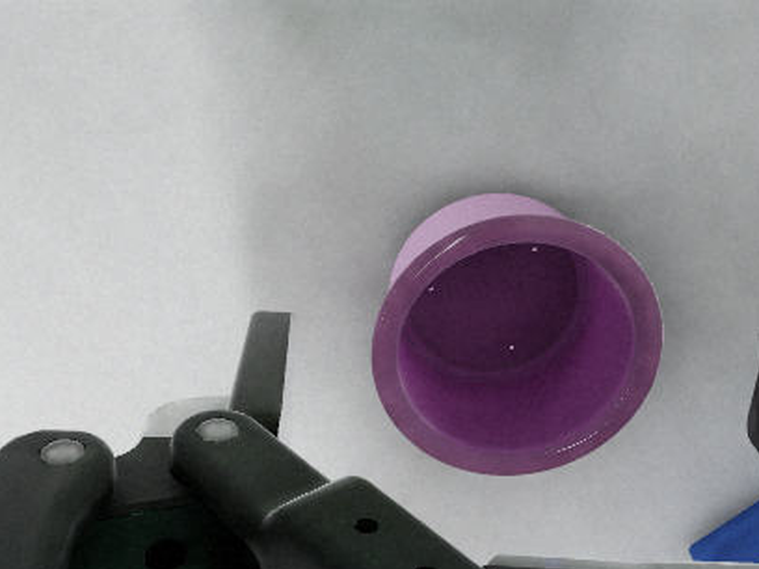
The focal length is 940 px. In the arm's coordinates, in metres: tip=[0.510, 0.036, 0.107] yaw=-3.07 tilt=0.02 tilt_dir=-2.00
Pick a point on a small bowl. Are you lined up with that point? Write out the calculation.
Small bowl: at (575, 343)
Going straight down, the gripper lands at: (472, 244)
Gap right in the image: about 0.026 m
Gap up in the image: about -0.023 m
Image right, in the arm's axes = (cos(yaw), sin(yaw)) = (cos(-3.07), sin(-3.07)) = (-0.997, -0.072)
Image up, in the arm's axes = (-sin(yaw), cos(yaw)) = (0.072, -0.997)
Move = gap right * image right + gap up * image up = 0.026 * (-0.997, -0.072) + (-0.023) * (0.072, -0.997) = (-0.028, 0.021) m
Target = tip + move = (0.510, 0.036) + (-0.028, 0.021) = (0.482, 0.057) m
Distance to move = sqrt((-0.028)^2 + 0.021^2) = 0.035 m
Lined up (within 0.02 m)? 0.035 >= 0.02, so no
